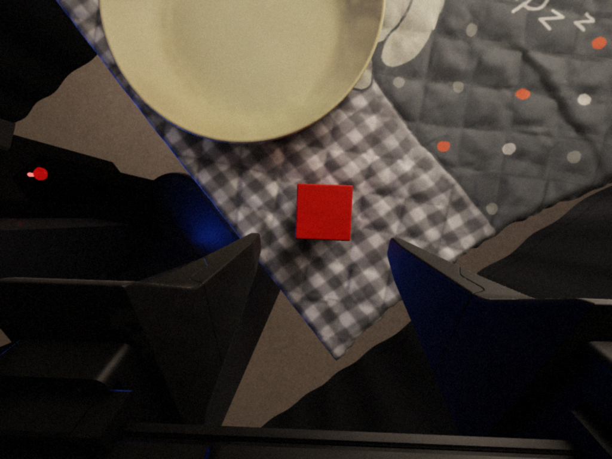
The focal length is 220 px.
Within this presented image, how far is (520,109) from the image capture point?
6.79 inches

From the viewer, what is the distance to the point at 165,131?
18.2 cm

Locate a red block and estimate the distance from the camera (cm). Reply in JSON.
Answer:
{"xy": [322, 204], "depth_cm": 12.7}

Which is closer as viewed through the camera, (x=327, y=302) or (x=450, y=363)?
(x=450, y=363)

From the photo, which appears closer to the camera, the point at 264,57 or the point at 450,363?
the point at 450,363

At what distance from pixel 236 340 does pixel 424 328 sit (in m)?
0.243

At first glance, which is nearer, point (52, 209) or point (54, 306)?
point (54, 306)

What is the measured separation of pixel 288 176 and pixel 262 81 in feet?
0.252

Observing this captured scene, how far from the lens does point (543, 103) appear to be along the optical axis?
6.74 inches

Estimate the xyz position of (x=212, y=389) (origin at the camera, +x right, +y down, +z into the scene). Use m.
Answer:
(-0.031, 0.053, 0.073)

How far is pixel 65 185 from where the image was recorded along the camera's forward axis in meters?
0.577

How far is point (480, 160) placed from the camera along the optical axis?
0.177 metres

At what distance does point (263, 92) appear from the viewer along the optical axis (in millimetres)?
177

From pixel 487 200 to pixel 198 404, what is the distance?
0.224 meters

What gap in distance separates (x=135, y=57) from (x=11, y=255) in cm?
55.1

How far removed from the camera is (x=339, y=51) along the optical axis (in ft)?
0.561

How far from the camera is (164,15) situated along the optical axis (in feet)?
0.571

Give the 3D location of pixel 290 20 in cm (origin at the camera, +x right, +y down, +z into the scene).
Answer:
(-1.2, -16.4, 17.4)
